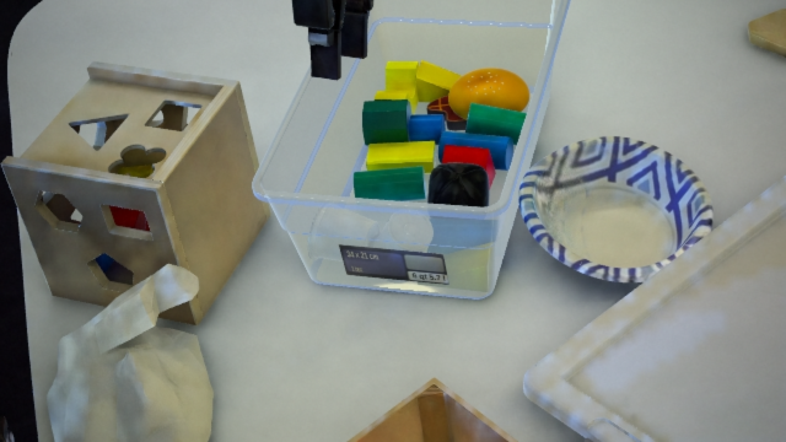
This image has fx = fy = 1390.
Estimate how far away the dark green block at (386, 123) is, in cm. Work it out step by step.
Actual size: about 3.7 cm
Edge pixels: (385, 100), (387, 142)
Size in the image = sqrt((387 - 385)^2 + (142 - 100)^2) = 42 px
Distance from the camera = focal length * actual size / size in the image = 1390 * 3.7 / 42 = 122.5 cm
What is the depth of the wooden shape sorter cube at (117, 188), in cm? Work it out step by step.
Actual size: about 22.8 cm
Edge pixels: (3, 173), (270, 210)
Size in the image = sqrt((270 - 3)^2 + (210 - 173)^2) = 270 px
Distance from the camera = focal length * actual size / size in the image = 1390 * 22.8 / 270 = 117.4 cm
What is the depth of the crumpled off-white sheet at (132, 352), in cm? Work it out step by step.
Actual size: about 10.8 cm
Edge pixels: (58, 352), (201, 352)
Size in the image = 201 - 58 = 143 px
Distance from the camera = focal length * actual size / size in the image = 1390 * 10.8 / 143 = 105.0 cm
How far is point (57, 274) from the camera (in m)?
1.140
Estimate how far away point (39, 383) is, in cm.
108.9
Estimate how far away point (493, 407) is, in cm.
101.5
